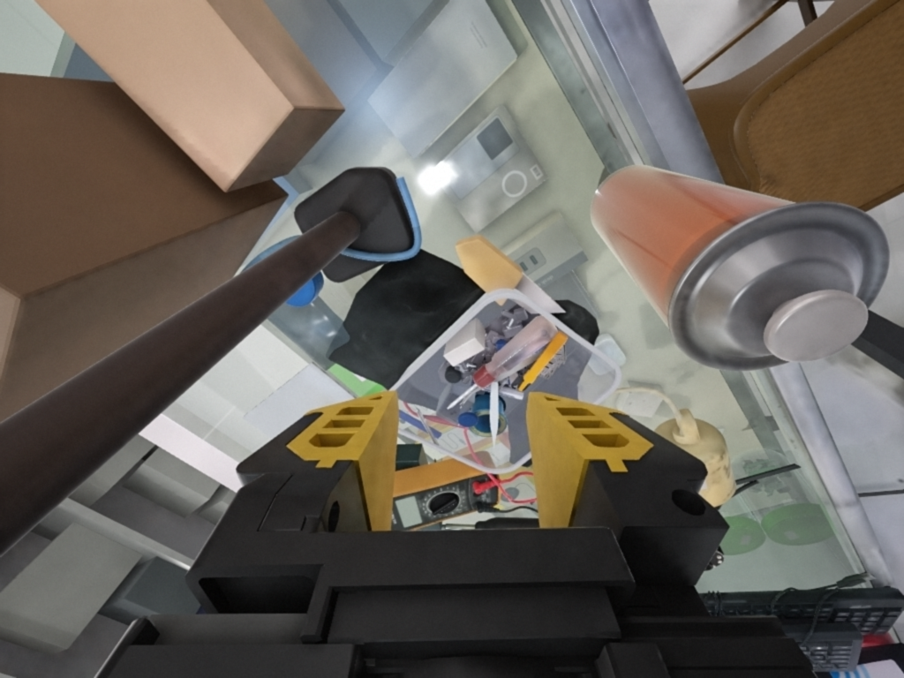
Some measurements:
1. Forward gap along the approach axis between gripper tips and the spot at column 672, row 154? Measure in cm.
That'd be 15.4 centimeters.
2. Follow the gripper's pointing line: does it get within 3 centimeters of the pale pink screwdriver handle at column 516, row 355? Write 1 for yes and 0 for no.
0
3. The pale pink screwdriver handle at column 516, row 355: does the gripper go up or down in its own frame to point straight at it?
Move the gripper down.
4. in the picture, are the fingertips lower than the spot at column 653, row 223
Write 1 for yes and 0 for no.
1.
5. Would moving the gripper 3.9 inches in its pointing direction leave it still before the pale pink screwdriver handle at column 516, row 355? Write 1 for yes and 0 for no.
1
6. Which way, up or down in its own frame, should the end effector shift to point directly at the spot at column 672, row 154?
Move up.
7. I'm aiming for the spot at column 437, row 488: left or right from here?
Hmm, left.
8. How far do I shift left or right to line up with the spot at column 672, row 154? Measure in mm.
147 millimeters right, more or less.
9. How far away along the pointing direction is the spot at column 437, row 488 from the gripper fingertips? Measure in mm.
Close to 153 millimeters.
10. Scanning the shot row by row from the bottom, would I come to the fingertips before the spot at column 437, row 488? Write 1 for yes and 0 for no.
0.
